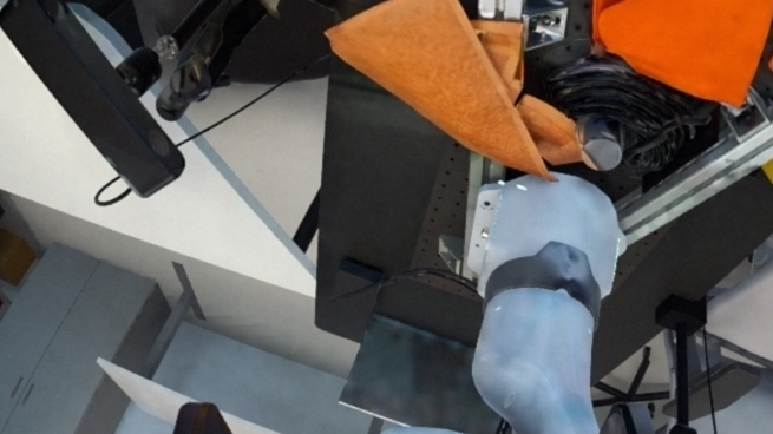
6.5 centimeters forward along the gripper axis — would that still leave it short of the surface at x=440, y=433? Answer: Yes.
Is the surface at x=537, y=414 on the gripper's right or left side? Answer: Confirmed: right.
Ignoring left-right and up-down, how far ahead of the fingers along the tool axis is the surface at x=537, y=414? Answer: The surface at x=537, y=414 is 0.174 meters ahead.
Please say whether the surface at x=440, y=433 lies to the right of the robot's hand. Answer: Yes.
